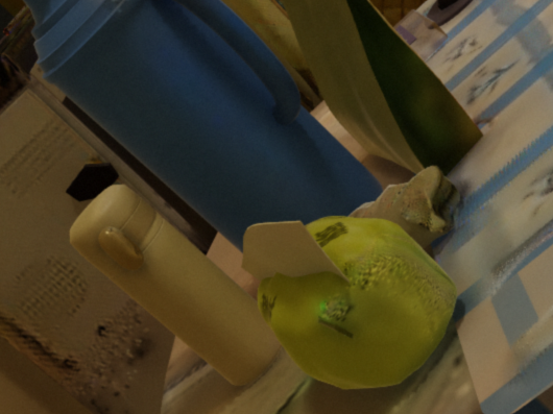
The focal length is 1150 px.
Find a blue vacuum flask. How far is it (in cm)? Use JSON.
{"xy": [203, 119], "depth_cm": 92.3}
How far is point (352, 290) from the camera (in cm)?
73.0
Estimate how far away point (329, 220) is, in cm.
80.2
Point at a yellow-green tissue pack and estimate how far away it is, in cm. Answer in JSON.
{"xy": [375, 274], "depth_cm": 72.9}
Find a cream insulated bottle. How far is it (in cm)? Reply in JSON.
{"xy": [149, 279], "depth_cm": 90.0}
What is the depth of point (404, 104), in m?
0.92
